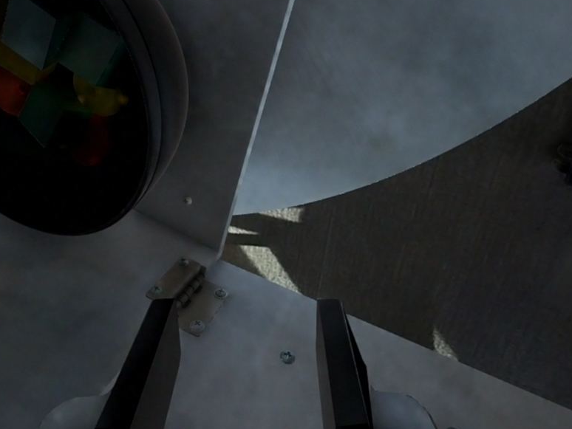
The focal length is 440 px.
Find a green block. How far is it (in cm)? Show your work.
Location: (41, 117)
Endpoints: (39, 142), (68, 89)
Size in the image = √((68 − 39)² + (142 − 89)²) = 60 px
True size ≈ 4.0 cm
Distance from the camera = focal length × true size / size in the image = 440 × 4.0 / 60 = 29.3 cm
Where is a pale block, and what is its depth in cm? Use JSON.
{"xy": [39, 38], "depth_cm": 23.1}
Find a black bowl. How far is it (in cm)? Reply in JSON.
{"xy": [151, 18], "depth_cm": 20.8}
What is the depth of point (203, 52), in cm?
26.4
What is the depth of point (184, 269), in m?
0.295
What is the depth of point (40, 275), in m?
0.261
